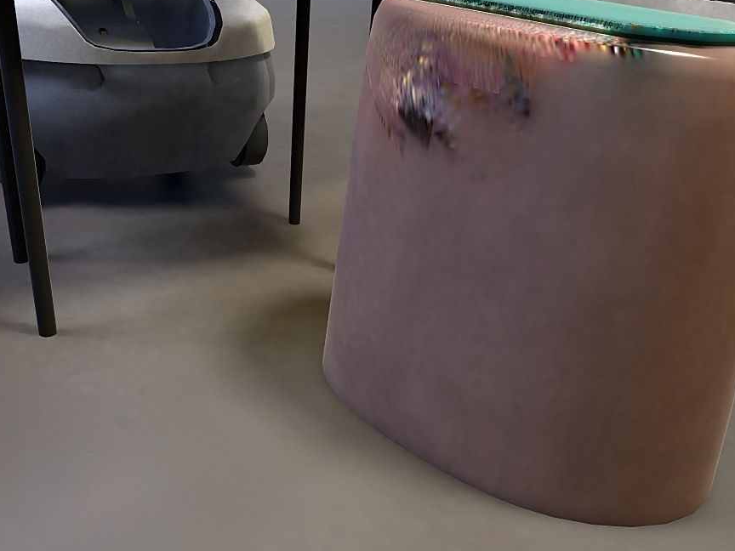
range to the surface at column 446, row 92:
25 inches
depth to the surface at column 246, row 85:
53 inches
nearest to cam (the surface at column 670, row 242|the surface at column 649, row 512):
the surface at column 670, row 242
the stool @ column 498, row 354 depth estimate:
26 inches
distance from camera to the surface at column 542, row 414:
26 inches
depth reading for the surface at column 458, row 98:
24 inches
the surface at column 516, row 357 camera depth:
26 inches
